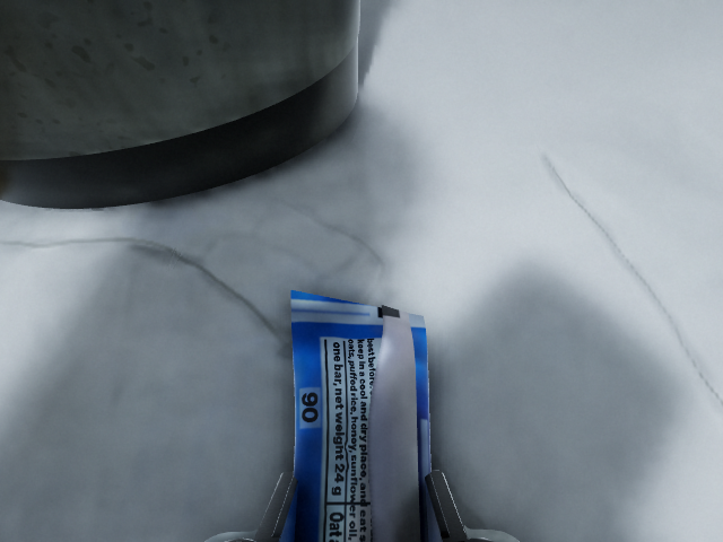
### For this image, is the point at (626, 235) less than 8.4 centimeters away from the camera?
Nope

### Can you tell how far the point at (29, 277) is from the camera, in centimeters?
18.4

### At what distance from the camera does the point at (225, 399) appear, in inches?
6.3

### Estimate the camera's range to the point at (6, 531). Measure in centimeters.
14.3

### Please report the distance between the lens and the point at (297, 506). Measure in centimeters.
12.3

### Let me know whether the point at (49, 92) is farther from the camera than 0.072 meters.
Yep

